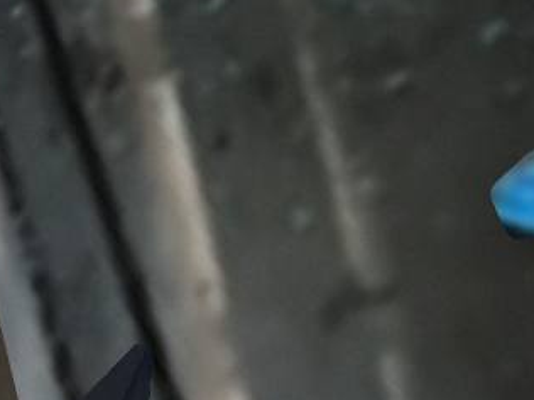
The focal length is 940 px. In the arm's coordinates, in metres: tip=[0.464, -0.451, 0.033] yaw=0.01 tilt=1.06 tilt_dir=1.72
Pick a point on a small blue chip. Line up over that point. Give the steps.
Small blue chip: pixel (526, 215)
Going straight down, the gripper lands at: (458, 377)
Gap right in the picture ≈ 0.013 m
Gap up in the picture ≈ 0.030 m
Picture right, in the arm's axes = (cos(yaw), sin(yaw)) = (cos(0.01), sin(0.01)) = (1.000, 0.010)
Picture up, in the arm's axes = (-sin(yaw), cos(yaw)) = (-0.010, 1.000)
Move = gap right · picture right + gap up · picture up = 0.013 · (1.000, 0.010) + 0.030 · (-0.010, 1.000) = (0.013, 0.030) m
Goal = tip + move = (0.464, -0.451) + (0.013, 0.030) = (0.477, -0.421) m
Distance to move = √(0.013² + 0.030²) = 0.033 m
Lined up to begin with (within 0.02 m)? 0.033 ≥ 0.02, so no
